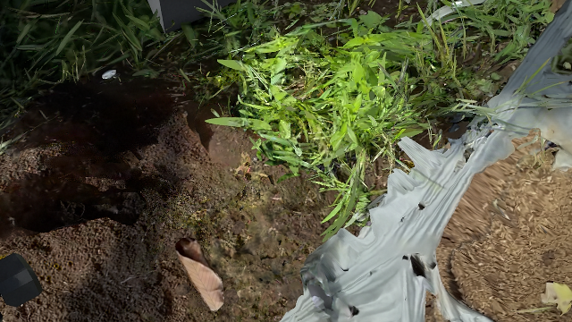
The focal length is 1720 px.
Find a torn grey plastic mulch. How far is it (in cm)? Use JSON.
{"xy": [337, 278], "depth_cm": 180.9}
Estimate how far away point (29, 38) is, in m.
2.167
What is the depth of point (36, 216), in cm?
190.5
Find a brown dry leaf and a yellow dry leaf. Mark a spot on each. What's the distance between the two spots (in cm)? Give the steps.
Brown dry leaf: pixel (191, 251), depth ≈ 186.3 cm
Yellow dry leaf: pixel (558, 292), depth ≈ 179.5 cm
Gap across the image ≈ 38.7 cm
Depth gap = 186.3 - 179.5 = 6.8 cm
Total distance = √(gap across the image² + depth gap²) = √(38.7² + 6.8²) = 39.3 cm
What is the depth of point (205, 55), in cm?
206.2
